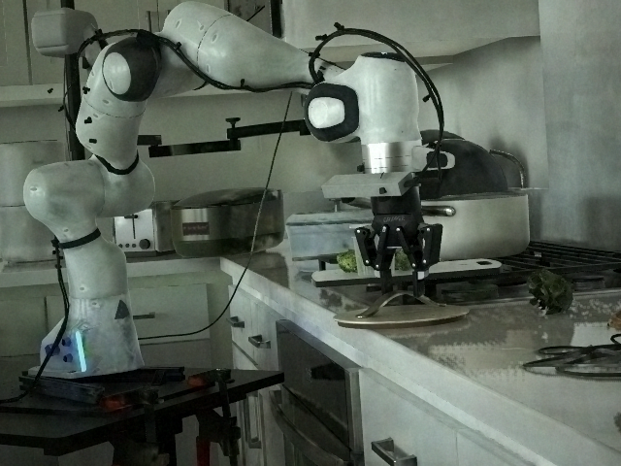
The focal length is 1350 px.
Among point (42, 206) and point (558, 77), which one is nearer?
point (42, 206)

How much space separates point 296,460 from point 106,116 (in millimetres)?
831

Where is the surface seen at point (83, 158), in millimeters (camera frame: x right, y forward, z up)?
(-486, 2880, 159)

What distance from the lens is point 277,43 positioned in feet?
6.957

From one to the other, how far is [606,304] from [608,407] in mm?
811

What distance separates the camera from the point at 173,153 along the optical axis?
10.582 ft

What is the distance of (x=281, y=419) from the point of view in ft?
8.296

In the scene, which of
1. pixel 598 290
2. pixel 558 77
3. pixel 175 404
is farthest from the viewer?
pixel 558 77

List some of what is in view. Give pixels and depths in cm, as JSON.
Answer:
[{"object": "cutting board", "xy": [450, 272], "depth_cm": 209.9}, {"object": "green vegetable", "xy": [557, 302], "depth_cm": 194.9}, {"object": "black cable", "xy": [598, 352], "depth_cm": 150.8}, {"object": "round pot lid", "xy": [424, 316], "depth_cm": 192.4}]

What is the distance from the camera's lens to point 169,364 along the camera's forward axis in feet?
12.418

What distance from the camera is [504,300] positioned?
2140 mm

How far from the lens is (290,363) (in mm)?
2687

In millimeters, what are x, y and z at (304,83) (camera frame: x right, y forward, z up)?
(-10, 2136, 236)

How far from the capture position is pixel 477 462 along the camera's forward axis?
1.478 metres

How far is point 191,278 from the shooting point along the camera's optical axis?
12.461 ft

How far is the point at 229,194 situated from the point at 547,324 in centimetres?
200.5

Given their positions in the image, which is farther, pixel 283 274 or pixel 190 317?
pixel 190 317

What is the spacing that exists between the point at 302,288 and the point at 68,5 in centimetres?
81.3
